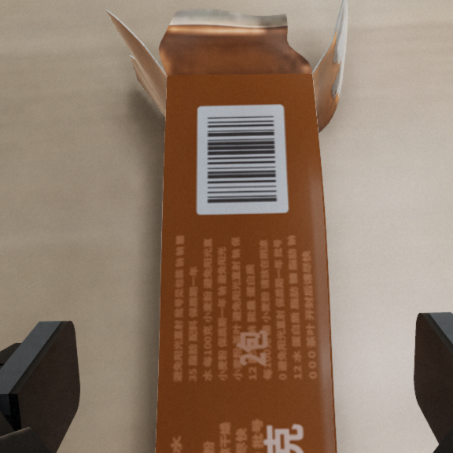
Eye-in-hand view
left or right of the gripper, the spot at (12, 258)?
left
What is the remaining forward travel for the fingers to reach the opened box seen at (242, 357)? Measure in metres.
0.028 metres
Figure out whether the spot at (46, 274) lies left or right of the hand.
left
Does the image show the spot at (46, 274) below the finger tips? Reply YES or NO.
NO
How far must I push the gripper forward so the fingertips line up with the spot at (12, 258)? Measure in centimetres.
9.8 centimetres
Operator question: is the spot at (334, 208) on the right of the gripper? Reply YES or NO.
YES
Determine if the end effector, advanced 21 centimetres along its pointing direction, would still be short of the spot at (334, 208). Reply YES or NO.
NO
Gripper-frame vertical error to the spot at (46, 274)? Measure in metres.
down 0.012 metres
